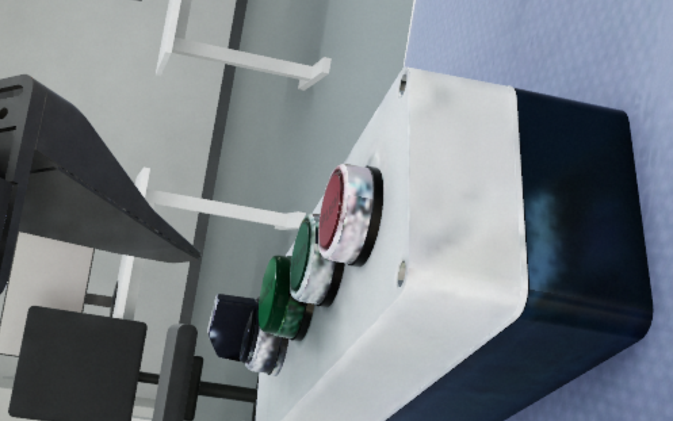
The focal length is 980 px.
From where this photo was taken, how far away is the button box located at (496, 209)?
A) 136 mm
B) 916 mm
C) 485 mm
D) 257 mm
D
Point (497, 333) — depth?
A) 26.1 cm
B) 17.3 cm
A
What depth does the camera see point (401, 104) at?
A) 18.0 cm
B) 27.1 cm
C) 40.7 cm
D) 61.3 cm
B
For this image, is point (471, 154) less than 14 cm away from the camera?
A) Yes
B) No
B
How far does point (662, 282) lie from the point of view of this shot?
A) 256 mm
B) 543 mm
A
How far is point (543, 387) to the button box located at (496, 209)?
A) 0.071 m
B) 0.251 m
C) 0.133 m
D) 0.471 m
A
